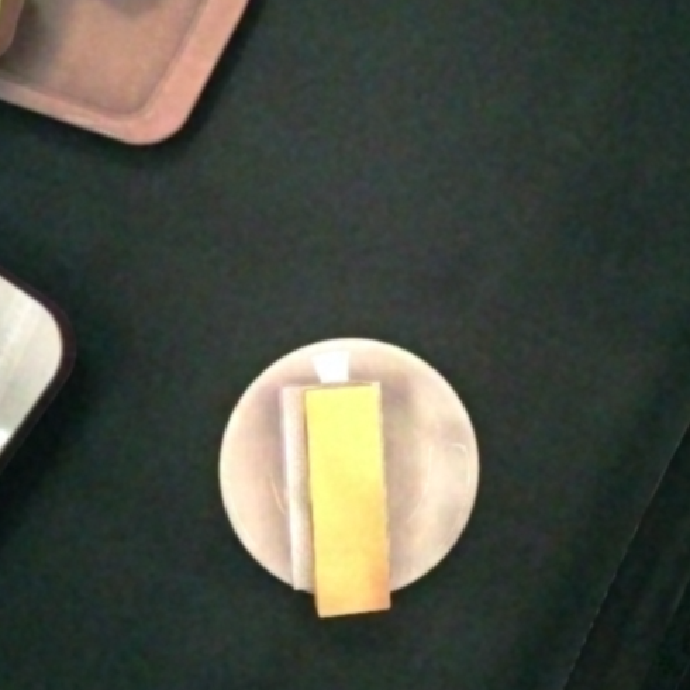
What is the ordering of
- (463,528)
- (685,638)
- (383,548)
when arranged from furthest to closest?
(685,638)
(463,528)
(383,548)

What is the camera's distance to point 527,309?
273mm

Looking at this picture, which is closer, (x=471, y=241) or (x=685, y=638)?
(x=471, y=241)

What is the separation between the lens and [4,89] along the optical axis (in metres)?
0.25

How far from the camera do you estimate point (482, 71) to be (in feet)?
0.89

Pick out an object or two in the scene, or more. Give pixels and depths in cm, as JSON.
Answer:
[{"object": "yellow-orange rectangular block", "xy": [347, 437], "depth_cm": 22.7}]

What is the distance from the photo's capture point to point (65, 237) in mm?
262

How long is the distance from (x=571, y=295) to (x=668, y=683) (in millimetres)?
1043

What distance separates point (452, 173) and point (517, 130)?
32 millimetres

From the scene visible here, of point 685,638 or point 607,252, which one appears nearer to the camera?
point 607,252

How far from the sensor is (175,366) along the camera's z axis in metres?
0.27

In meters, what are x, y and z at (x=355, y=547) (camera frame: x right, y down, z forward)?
(0.004, 0.067, 0.227)

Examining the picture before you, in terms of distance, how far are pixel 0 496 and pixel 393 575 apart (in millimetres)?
153

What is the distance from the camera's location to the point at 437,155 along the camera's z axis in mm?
270

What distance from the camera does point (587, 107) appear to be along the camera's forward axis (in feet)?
0.90

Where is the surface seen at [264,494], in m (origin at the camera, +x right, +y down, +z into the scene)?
(-0.031, 0.057, 0.261)

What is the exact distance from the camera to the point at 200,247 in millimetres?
265

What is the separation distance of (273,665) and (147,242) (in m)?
0.17
